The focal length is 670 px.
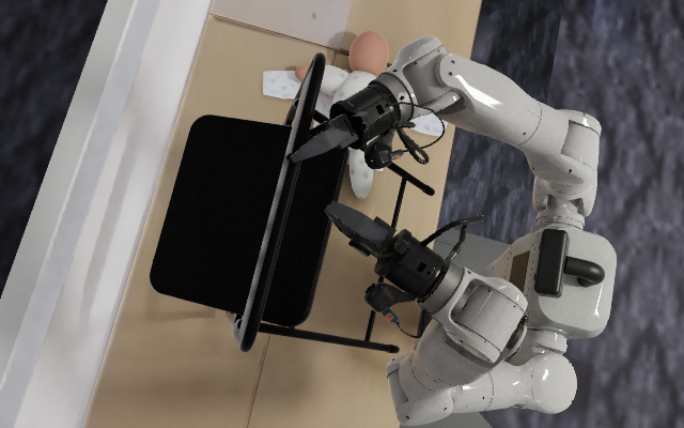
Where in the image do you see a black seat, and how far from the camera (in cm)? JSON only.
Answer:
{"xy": [233, 207], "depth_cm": 129.6}

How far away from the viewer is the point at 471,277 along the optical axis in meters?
0.892

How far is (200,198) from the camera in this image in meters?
1.324

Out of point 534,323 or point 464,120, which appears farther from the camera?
point 534,323

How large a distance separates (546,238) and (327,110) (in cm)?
90.8

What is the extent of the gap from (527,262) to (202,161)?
0.688m

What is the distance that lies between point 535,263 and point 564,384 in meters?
0.235

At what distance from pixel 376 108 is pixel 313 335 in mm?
527

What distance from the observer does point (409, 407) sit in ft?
3.649

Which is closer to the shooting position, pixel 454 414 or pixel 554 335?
pixel 554 335

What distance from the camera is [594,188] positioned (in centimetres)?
136.3

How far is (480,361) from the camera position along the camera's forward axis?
37.20 inches

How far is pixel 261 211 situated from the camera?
4.184ft

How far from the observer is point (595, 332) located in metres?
1.295

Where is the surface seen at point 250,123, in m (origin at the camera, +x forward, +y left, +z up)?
(1.323, 0.182, 0.179)

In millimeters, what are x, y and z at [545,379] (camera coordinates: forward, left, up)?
(1254, -383, -311)

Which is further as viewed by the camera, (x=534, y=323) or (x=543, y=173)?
(x=534, y=323)

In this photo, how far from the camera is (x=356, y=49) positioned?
1921mm
